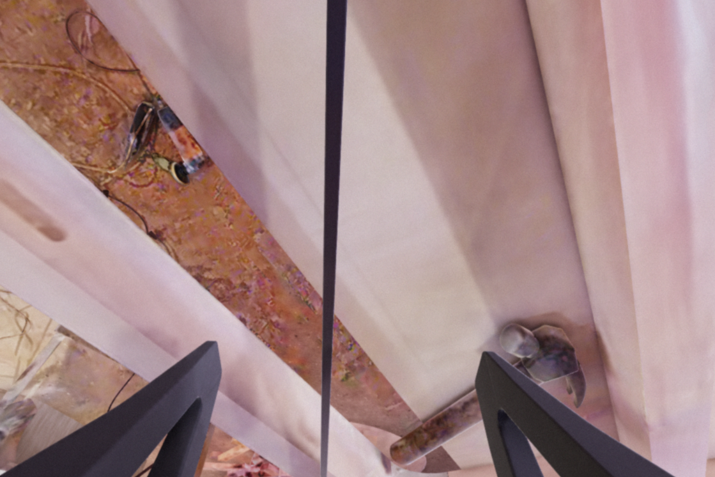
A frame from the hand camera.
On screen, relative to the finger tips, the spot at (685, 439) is lower.
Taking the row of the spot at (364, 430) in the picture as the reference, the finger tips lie above it.
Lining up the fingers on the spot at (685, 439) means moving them 0.334 metres to the right and 0.254 metres down.
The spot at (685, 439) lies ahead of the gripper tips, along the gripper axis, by 0.149 metres.
